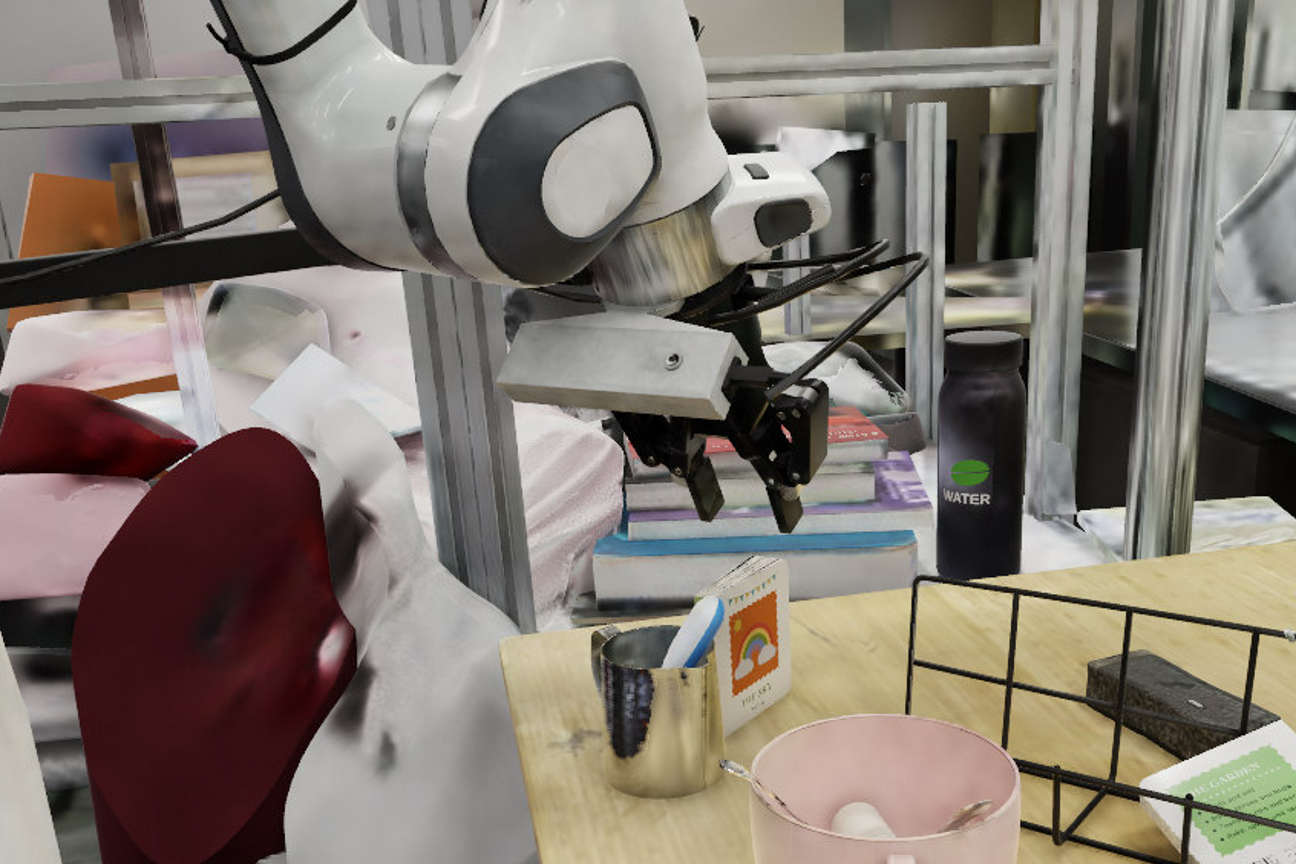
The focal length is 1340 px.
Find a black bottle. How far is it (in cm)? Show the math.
Location: (994, 380)
Opposite edges: (937, 455), (1024, 456)
Size in pixels = √((1024 - 937)² + (456 - 455)²) = 87 px
True size ≈ 7.8 cm
Distance from the camera = focal length · true size / size in pixels = 1340 · 7.8 / 87 = 120.1 cm
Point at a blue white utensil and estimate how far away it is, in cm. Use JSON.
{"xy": [703, 613], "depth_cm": 79.4}
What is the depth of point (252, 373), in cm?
138.1
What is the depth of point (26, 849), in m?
0.405
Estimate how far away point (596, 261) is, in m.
0.694
